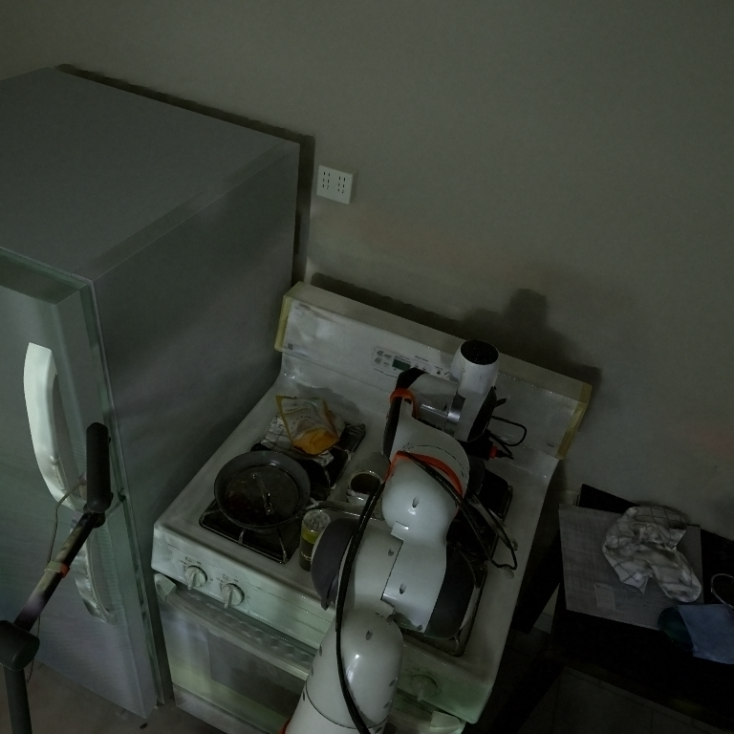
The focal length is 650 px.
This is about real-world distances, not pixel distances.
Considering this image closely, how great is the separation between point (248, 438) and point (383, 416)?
1.155ft

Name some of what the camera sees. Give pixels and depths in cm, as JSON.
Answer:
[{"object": "checkered cloth", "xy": [643, 559], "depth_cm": 162.6}, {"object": "blue cloth", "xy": [711, 624], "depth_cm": 154.7}, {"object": "grey placemat", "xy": [584, 527], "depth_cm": 173.8}, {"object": "frying pan", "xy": [260, 457], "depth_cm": 148.7}]

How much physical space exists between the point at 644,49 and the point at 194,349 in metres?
1.040

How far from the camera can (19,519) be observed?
4.594ft

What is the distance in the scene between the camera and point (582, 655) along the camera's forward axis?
1.514 m

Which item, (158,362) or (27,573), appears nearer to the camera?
(158,362)

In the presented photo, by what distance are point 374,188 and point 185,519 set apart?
0.884 m

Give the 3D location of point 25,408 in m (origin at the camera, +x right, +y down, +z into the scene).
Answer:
(-0.581, 0.071, 1.110)

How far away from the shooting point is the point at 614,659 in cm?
147.5

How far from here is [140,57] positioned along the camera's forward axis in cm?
162.2

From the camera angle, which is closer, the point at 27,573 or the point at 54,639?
the point at 27,573

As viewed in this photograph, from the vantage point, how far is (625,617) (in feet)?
5.083

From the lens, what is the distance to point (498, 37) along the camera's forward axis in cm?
129.2

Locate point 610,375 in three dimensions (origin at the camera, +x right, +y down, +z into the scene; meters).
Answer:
(0.610, 0.020, 1.637)

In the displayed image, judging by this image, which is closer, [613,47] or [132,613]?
[613,47]

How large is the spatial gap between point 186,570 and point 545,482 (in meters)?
0.860

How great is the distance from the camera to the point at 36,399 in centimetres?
101.7

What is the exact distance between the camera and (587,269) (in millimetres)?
1499
